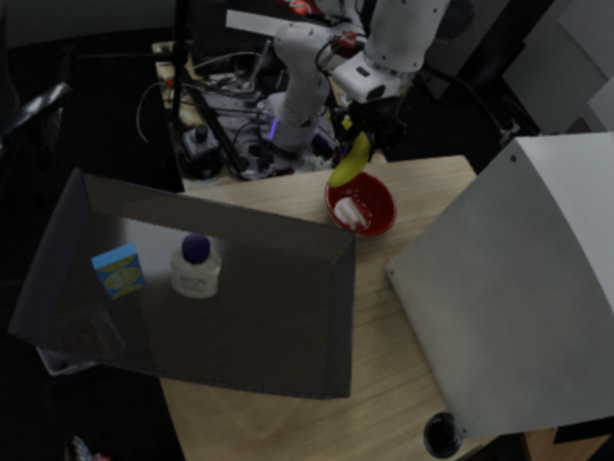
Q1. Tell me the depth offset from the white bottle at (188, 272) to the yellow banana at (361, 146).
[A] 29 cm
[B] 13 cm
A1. B

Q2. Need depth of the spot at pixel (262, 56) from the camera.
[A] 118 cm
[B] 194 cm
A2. A

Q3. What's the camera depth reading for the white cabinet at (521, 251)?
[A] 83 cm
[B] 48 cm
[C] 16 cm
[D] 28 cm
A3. B

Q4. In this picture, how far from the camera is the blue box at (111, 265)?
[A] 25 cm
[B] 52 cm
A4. B

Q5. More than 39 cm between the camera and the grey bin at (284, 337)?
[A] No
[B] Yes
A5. B

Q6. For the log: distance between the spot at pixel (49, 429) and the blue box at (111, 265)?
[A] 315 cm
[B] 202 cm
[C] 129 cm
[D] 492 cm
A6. C

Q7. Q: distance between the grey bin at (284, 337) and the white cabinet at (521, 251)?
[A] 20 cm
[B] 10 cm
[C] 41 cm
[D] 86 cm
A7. C

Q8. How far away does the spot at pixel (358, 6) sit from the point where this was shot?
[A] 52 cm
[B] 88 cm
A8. A

